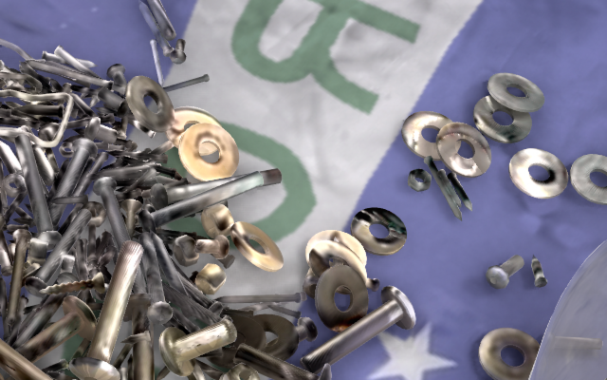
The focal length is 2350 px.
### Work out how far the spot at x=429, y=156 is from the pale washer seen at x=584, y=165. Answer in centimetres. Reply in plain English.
approx 4.4 cm

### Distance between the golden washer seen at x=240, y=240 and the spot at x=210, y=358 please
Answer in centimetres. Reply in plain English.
Roughly 3.3 cm in a straight line.

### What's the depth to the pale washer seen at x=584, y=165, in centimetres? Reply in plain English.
63.9 cm or so.

